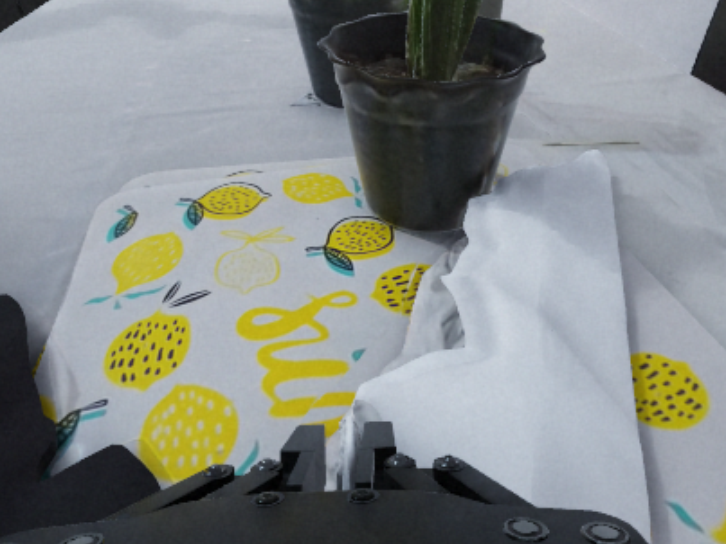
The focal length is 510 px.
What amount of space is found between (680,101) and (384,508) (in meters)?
0.499

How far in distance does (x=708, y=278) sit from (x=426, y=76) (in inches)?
7.41

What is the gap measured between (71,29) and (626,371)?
2.329 feet

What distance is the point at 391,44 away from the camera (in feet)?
0.998

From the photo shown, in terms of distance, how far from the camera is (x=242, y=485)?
10.5cm

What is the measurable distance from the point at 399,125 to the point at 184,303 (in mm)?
138

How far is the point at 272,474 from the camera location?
0.109 m

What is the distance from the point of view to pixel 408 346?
0.231 m

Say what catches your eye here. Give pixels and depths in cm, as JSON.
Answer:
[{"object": "black pot", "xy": [431, 166], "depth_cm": 25.8}, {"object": "lemon placemat", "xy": [182, 173], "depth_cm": 35.8}]

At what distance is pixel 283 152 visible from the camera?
1.257 ft

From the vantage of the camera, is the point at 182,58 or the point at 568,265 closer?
the point at 568,265

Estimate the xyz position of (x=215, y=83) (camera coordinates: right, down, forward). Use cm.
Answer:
(-14.2, -18.4, 48.6)

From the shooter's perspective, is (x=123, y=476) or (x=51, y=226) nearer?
(x=123, y=476)

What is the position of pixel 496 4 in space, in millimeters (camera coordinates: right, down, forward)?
(94, -190, 338)

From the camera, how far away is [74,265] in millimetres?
292

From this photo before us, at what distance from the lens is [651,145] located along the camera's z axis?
0.382 m

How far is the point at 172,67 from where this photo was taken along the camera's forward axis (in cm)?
52.0
